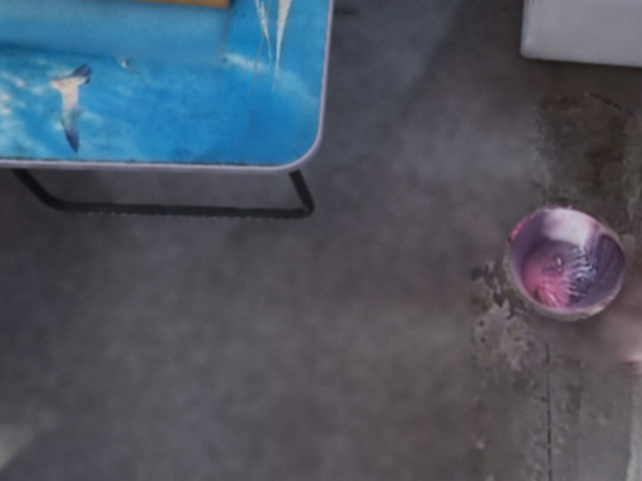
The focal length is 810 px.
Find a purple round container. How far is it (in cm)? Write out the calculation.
Location: (542, 257)
Opposite edges: (504, 262), (625, 262)
Apparent size = 625 − 504 = 121 px
Actual size ≈ 18.1 cm
Depth = focal length × actual size / apparent size = 810 × 18.1 / 121 = 121.2 cm
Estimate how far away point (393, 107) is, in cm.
137.9
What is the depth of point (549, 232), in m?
1.28
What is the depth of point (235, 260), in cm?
129.0
